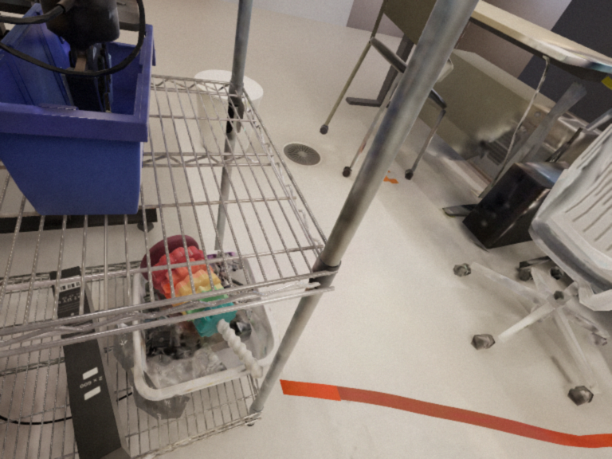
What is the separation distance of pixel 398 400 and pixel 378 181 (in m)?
0.986

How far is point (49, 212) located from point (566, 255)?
1.281 m

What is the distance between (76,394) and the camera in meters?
0.643

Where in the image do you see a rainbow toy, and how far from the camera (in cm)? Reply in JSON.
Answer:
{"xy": [243, 353], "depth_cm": 69.8}

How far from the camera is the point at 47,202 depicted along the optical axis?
34.5 cm

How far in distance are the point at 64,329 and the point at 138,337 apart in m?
0.483

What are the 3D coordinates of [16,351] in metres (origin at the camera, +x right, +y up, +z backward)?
(-0.254, -0.106, -0.284)

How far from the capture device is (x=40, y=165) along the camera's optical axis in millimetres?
311

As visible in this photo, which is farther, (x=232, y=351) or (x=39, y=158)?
(x=232, y=351)

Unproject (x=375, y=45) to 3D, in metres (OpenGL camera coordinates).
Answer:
(0.343, 0.909, -1.597)

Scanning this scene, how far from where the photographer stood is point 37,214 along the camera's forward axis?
0.366 m

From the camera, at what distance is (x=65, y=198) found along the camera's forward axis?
0.348 meters

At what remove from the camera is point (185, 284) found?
74.7cm

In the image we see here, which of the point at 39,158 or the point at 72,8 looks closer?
the point at 39,158

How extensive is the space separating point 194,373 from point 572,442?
129.3cm

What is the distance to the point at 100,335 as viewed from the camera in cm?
31.0

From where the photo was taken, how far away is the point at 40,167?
0.313 m

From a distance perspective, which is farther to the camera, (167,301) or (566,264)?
(566,264)
